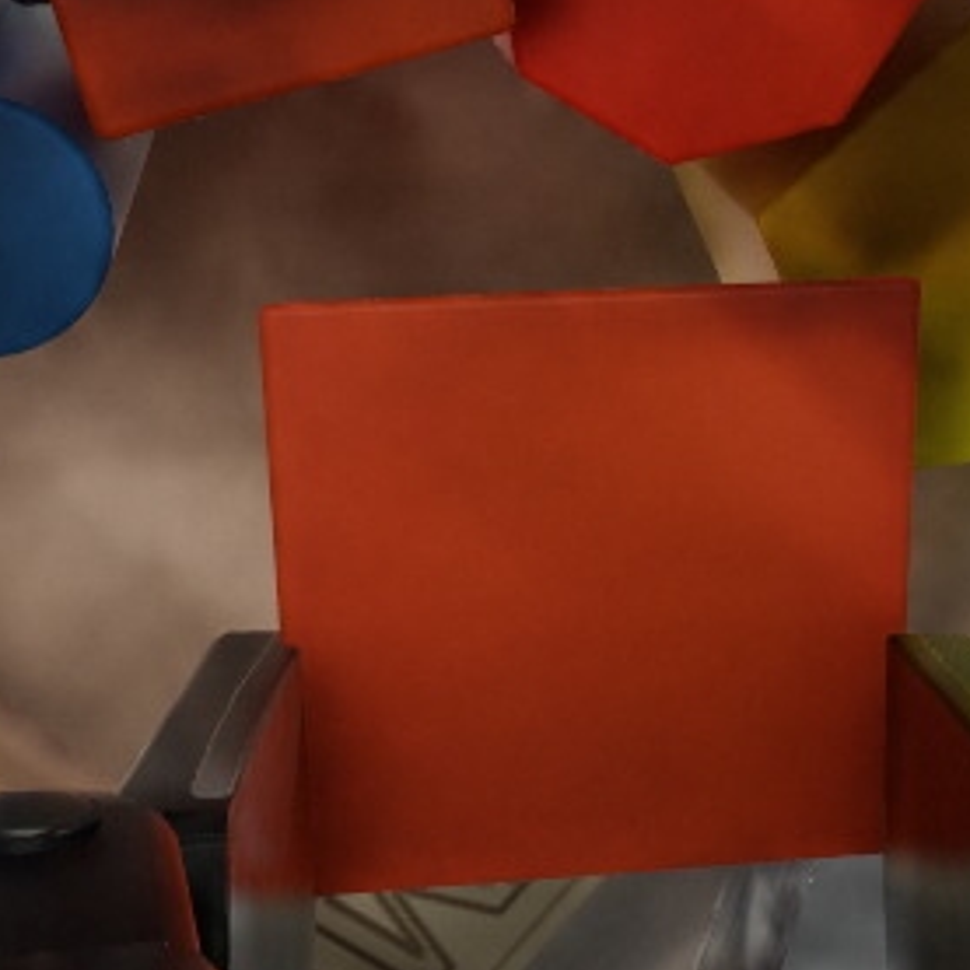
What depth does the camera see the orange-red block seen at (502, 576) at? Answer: 11.3 centimeters.
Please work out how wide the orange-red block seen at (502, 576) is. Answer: 3.9 centimeters.
